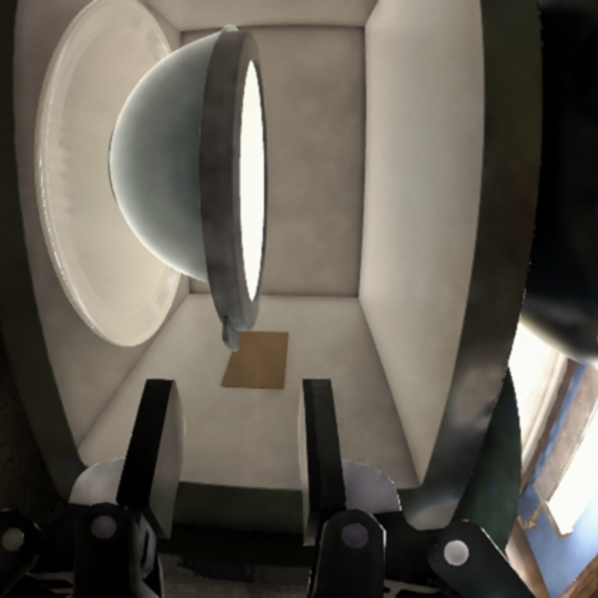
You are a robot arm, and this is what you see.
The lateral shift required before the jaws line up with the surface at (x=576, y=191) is 0.14m to the right.
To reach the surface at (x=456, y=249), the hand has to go right.
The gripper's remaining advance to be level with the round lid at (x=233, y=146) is 0.09m.
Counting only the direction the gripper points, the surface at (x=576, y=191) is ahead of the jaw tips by 0.06m.
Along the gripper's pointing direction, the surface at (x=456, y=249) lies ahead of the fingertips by 0.08m.
